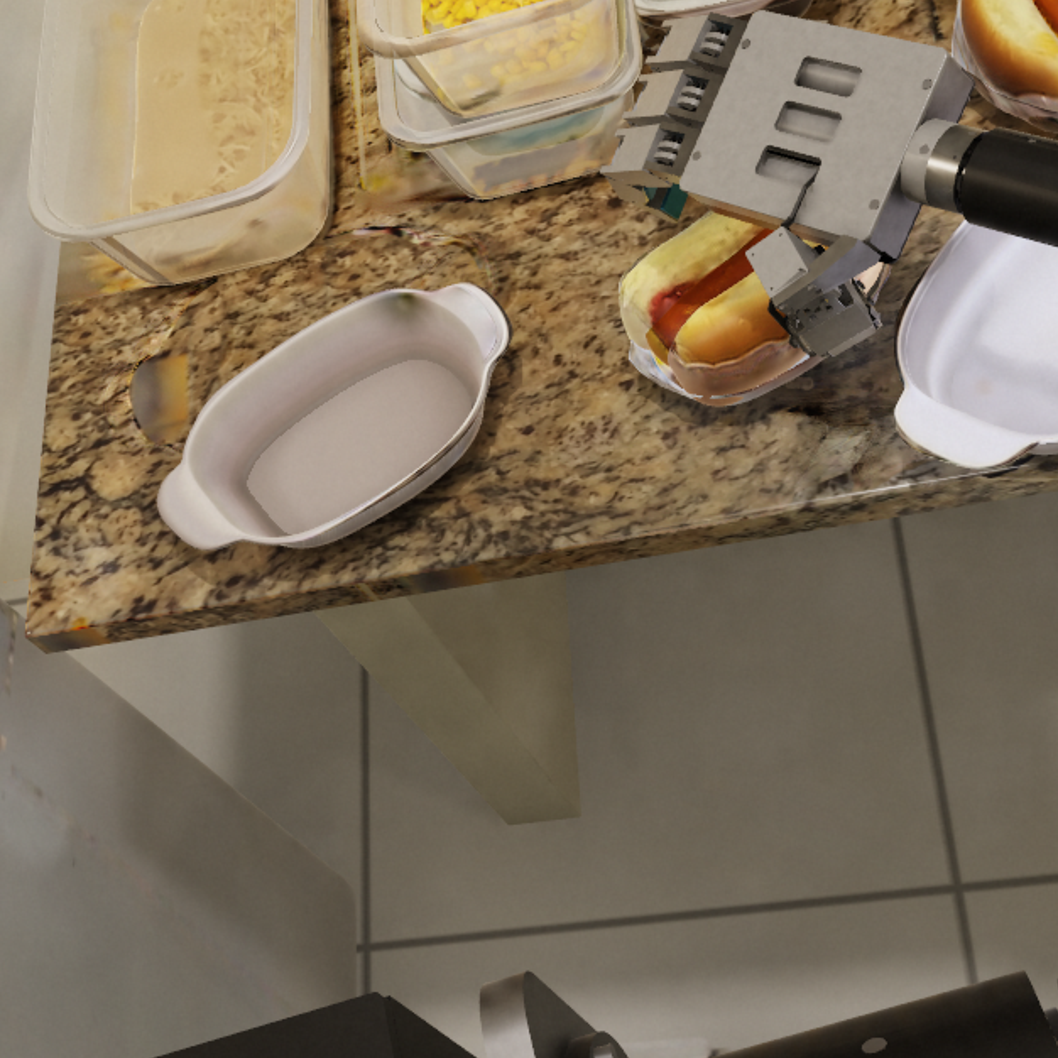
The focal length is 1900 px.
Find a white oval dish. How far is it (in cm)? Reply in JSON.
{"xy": [323, 436], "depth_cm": 120.9}
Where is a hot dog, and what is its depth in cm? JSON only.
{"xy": [1041, 76], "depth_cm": 108.5}
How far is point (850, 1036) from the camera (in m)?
0.614
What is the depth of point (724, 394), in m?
1.084
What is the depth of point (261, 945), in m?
1.751
